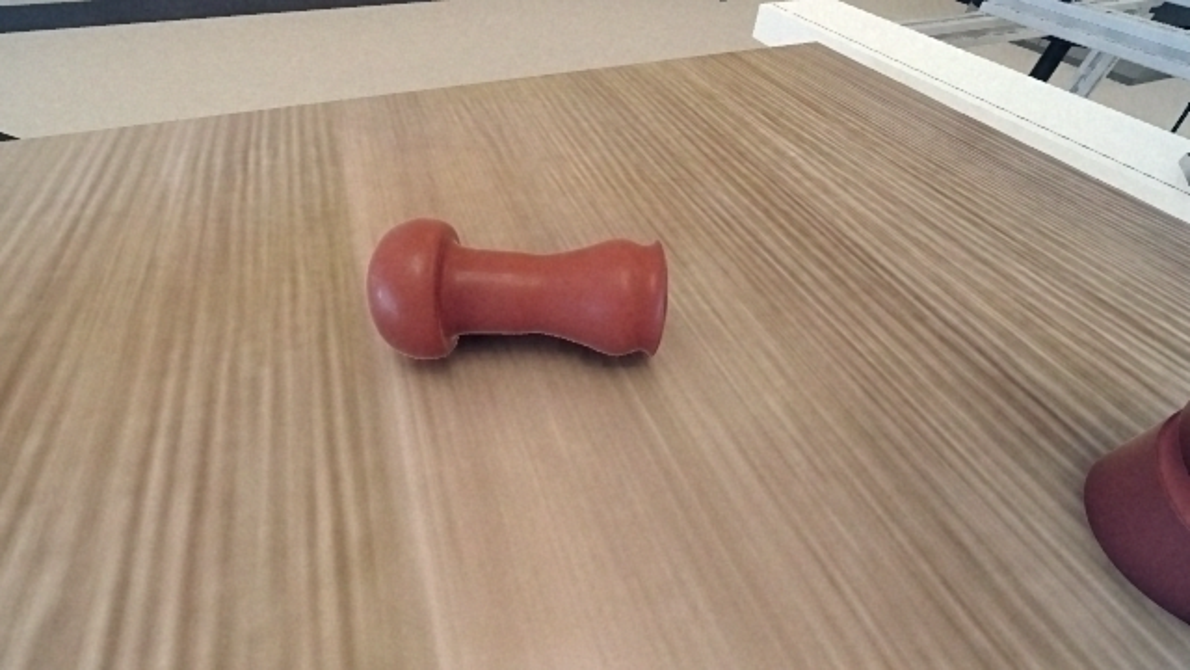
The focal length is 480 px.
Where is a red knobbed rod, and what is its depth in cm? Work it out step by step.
Location: (595, 296)
Opposite edges: (366, 288), (667, 288)
Span in the image = 667 − 366 = 301 px
Physical span ≈ 5.4 cm
Depth = focal length × physical span / span in the image = 480 × 5.4 / 301 = 8.6 cm
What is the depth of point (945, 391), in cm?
10.3
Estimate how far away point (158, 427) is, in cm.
9.1
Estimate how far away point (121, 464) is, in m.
0.086
